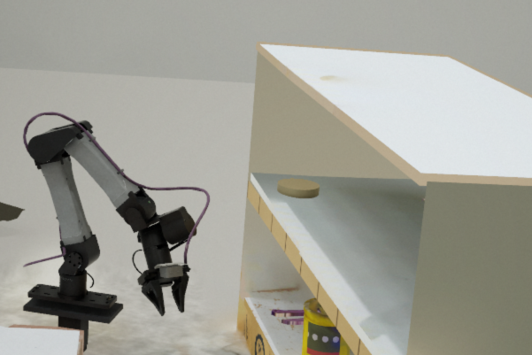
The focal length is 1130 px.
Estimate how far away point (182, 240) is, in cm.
256.1
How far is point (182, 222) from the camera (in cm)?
253.8
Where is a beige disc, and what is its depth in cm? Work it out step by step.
Pixel: (295, 185)
Edges: (277, 186), (319, 190)
Apparent span = sqrt((319 - 277)^2 + (190 - 186)^2) = 42 px
Real span: about 9.9 cm
Depth = focal length * real span / apparent span = 1130 * 9.9 / 42 = 266.4 cm
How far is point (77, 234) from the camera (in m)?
2.596
